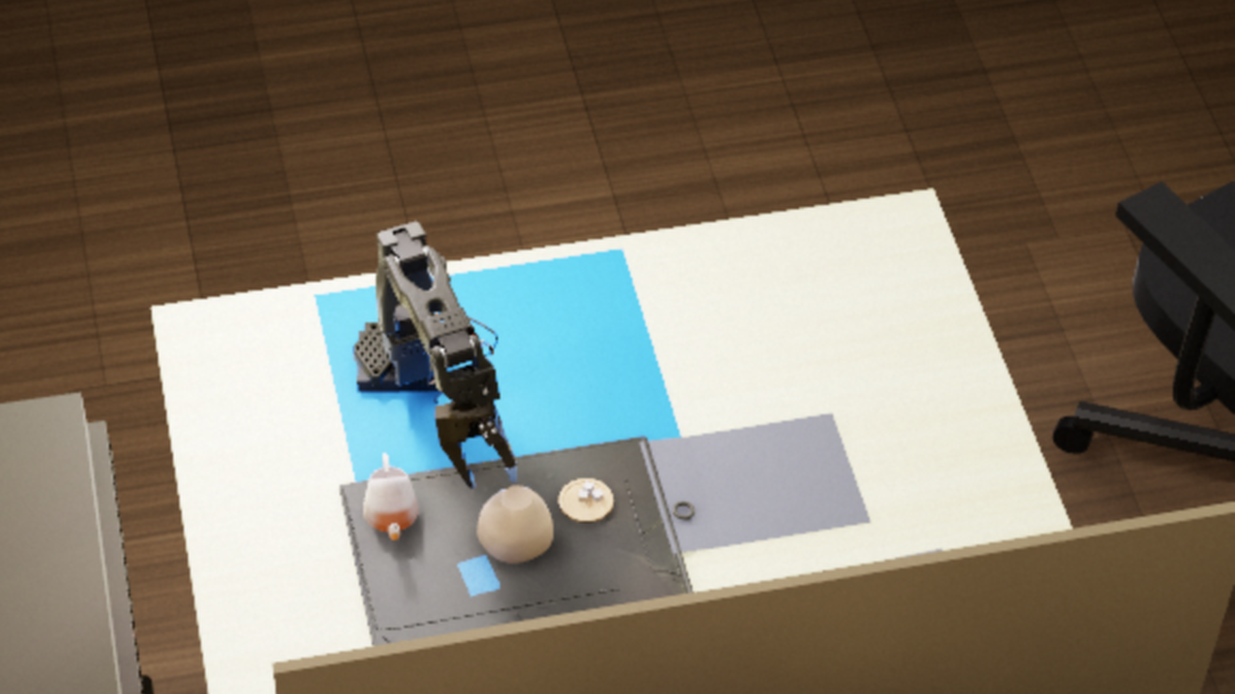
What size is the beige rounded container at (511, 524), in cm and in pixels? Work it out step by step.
Actual span ≈ 8.5 cm
Edge pixels: (489, 553), (542, 500)
Apparent span = √((542 − 489)² + (553 − 500)²) = 75 px
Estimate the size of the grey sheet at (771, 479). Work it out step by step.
Actual span ≈ 22.1 cm
Edge pixels: (664, 497), (852, 466)
Apparent span = √((852 − 664)² + (497 − 466)²) = 191 px
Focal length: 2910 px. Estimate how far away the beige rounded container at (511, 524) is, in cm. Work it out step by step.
Distance = focal length × actual span ÷ apparent span = 2910 × 8.5 ÷ 75 = 329.8 cm
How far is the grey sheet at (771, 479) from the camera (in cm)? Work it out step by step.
Distance = focal length × actual span ÷ apparent span = 2910 × 22.1 ÷ 191 = 336.7 cm
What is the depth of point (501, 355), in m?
3.432
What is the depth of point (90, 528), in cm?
311.8
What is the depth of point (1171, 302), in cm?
383.8
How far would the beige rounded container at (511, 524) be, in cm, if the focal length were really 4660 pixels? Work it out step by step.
Distance = focal length × actual span ÷ apparent span = 4660 × 8.5 ÷ 75 = 528.1 cm
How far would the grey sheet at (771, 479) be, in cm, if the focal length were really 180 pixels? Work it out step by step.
Distance = focal length × actual span ÷ apparent span = 180 × 22.1 ÷ 191 = 20.8 cm
